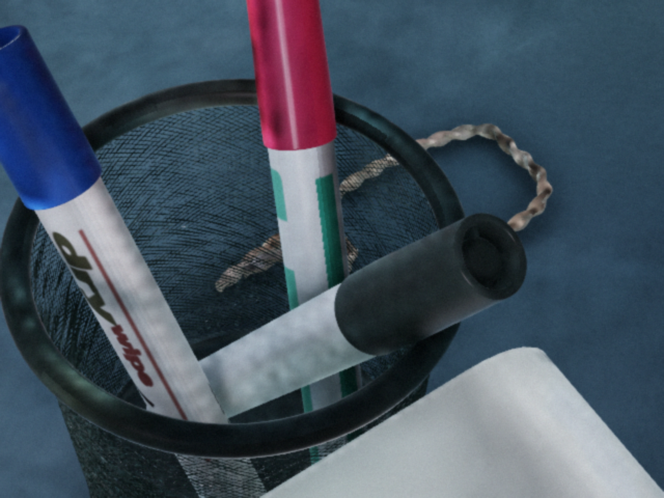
From the camera, how far is the surface at <141, 363> (cm)?
22.5 cm

From the camera, how far is the rope @ <523, 161> (cm)?
34.8 cm

Range to the pen cup @ <155, 441> (cm)?
18.2 cm

Which is nearer to the camera, would you say: the red marker @ <300, 238> or the surface at <82, 112>?
the red marker @ <300, 238>

Estimate depth: the blue marker @ <163, 352>. Answer in cm.
22.5 cm

Please report the distance between the lens and the surface at <148, 383>. Answer in cm.
22.8 cm

